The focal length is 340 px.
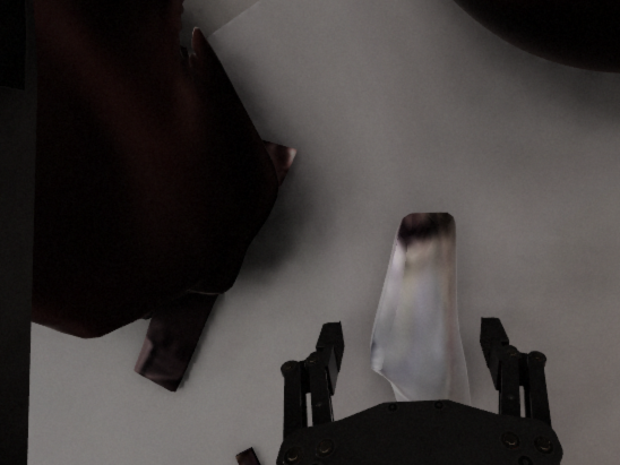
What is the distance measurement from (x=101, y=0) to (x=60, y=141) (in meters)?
0.064

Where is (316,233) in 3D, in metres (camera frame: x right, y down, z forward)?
(0.011, 0.000, 0.215)

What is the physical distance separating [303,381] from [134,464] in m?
0.184

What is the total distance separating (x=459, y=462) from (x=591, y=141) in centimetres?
18.6

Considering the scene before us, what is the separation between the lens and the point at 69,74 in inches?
7.33

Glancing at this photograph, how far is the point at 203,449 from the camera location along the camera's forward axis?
25.4cm

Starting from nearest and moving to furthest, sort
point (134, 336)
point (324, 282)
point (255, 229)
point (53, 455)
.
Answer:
point (255, 229) < point (324, 282) < point (134, 336) < point (53, 455)

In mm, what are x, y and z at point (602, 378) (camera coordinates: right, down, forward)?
(191, 95, 172)

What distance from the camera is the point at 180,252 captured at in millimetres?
184

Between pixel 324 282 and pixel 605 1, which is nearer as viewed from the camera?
pixel 605 1

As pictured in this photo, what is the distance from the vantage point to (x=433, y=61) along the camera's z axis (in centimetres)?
18.3

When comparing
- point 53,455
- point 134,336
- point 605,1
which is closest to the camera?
point 605,1

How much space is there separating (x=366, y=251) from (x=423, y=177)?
0.058 m

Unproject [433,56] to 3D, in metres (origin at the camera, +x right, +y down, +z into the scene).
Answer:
(0.076, -0.102, 0.183)

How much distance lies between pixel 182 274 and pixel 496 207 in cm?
17.4

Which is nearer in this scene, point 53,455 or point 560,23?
point 560,23

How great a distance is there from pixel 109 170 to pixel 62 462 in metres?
0.213

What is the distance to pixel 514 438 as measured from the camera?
0.092 m

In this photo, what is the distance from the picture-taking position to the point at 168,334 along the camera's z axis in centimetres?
24.4

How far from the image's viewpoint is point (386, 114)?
0.194 m

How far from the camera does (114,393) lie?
0.265 metres

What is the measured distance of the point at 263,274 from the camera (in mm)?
227
